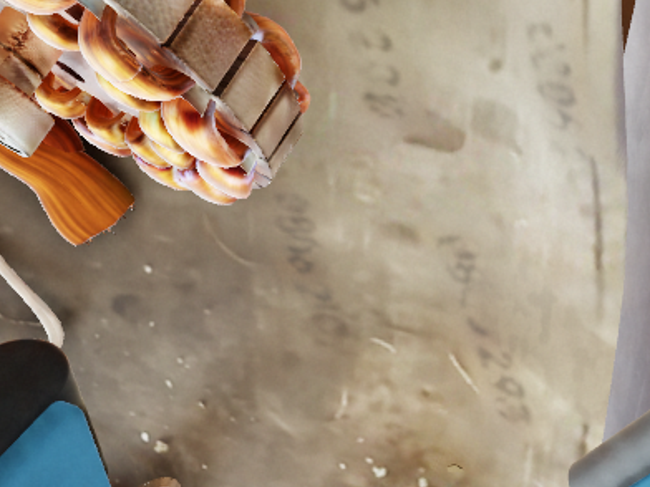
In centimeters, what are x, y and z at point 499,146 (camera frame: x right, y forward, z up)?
(5.2, 26.9, 2.9)

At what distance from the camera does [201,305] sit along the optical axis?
0.323 metres

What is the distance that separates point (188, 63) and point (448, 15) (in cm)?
11.5

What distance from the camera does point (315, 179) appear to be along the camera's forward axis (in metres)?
0.292

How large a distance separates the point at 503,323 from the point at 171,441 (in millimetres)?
140

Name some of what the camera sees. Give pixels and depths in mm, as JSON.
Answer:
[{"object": "copper wound motor stator", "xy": [128, 4], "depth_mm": 152}]

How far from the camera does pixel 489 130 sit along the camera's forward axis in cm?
26.8

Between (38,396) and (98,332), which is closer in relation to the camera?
(38,396)

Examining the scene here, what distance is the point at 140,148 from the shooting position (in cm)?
22.8

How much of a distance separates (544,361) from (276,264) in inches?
3.76

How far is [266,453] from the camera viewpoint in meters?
0.355

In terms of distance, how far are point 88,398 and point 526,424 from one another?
16.5 cm

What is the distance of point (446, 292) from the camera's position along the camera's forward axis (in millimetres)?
305

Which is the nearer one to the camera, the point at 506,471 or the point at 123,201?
the point at 123,201

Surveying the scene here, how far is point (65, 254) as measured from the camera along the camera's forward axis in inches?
12.44

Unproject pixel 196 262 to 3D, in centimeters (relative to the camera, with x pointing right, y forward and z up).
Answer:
(-4.5, 31.3, -0.7)

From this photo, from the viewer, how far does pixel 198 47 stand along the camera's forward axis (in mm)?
162

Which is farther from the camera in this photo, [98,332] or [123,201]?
[98,332]
